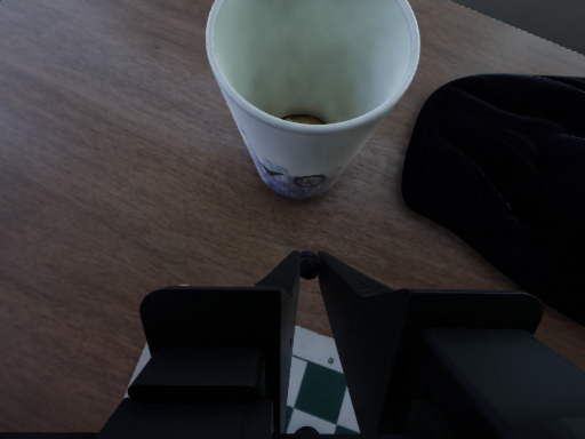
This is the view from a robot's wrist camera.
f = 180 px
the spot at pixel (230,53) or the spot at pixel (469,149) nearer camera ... the spot at pixel (230,53)
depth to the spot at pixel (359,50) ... 112 mm
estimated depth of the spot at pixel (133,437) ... 29 mm
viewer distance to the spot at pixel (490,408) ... 25 mm
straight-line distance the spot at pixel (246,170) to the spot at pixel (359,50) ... 129 mm
